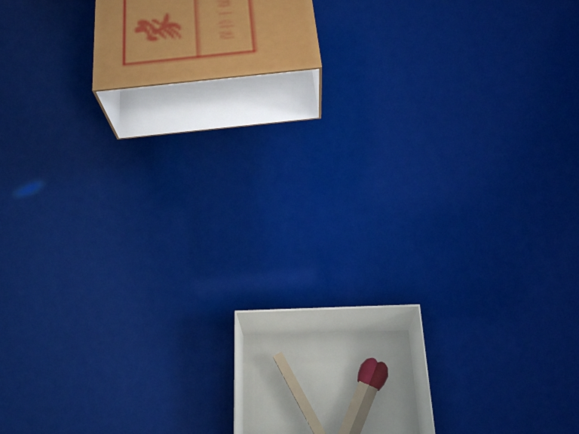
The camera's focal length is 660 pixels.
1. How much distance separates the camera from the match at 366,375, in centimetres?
13
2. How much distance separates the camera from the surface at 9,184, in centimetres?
15
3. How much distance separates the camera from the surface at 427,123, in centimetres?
16
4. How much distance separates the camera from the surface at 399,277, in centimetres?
14
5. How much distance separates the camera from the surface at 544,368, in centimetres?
13
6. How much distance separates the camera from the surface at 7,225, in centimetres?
15
